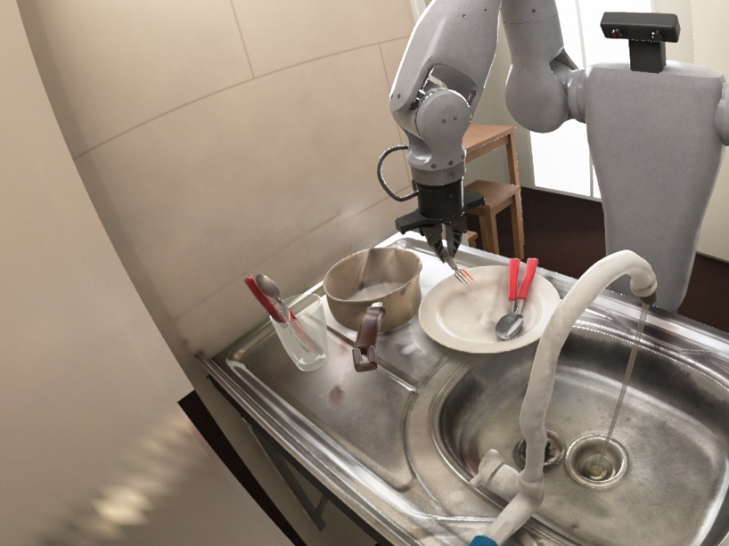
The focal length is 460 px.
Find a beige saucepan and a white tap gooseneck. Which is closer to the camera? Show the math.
Beige saucepan: at (371, 275), depth ≈ 89.4 cm
White tap gooseneck: at (589, 283), depth ≈ 31.6 cm
Compare the depths: 31.6 < 89.4
Closer to the camera: white tap gooseneck
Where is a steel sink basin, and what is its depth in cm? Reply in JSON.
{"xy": [658, 382], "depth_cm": 63.5}
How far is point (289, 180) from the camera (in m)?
0.806
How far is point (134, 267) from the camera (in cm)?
65.8
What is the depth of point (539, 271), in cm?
81.0
